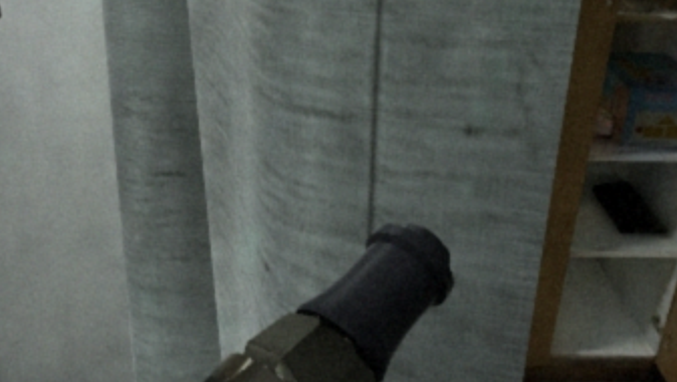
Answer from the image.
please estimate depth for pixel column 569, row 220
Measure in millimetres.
1917 mm.
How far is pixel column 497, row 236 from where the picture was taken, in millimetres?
151 mm.
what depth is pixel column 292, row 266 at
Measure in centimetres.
17 cm.
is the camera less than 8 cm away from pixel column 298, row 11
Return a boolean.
False
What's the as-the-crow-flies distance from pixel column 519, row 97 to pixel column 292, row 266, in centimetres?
7 cm.
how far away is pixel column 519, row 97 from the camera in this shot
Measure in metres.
0.14 m.
